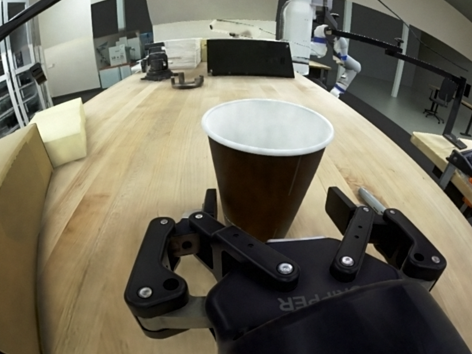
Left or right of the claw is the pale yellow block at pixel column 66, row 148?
left
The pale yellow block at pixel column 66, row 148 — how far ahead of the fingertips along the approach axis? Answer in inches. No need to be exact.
around 5 in
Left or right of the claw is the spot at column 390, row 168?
right
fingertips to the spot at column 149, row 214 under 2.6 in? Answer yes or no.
no
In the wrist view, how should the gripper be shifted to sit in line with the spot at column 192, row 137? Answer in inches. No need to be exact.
left by 4 in, up by 0 in
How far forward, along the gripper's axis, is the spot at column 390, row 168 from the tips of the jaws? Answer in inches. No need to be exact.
around 4 in
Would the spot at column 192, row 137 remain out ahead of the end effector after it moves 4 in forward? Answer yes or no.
yes
